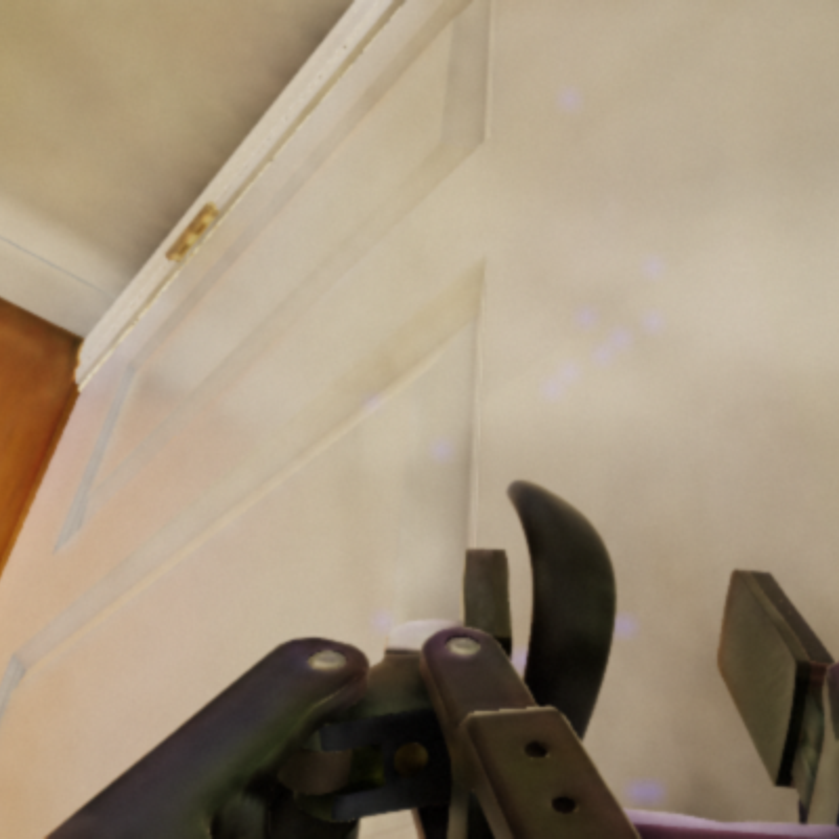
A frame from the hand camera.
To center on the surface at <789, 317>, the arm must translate right.
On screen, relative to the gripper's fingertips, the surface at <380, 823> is lower.
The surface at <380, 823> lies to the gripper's left.
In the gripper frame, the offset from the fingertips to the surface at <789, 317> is 0.058 m to the right, 0.049 m up and 0.077 m forward.
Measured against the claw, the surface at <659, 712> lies right.
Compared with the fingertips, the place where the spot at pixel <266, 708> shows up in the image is lower.
